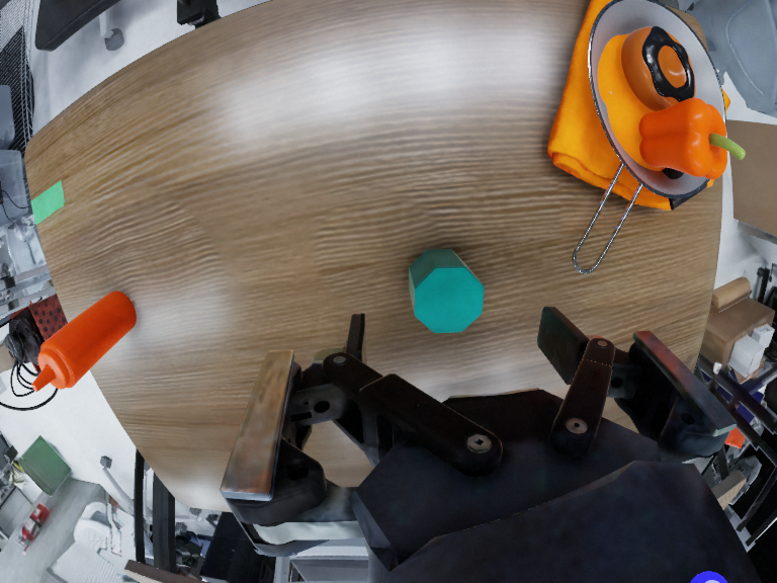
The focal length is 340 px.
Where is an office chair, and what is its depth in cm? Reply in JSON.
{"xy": [116, 38], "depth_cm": 59.3}
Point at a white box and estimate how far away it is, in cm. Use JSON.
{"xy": [749, 354], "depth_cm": 72.7}
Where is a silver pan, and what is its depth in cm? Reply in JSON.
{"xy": [626, 12], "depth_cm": 12.1}
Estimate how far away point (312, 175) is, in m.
0.190
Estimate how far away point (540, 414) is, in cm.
8.4
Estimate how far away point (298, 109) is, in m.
0.175
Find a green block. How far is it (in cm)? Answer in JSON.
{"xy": [441, 299], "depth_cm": 17.5}
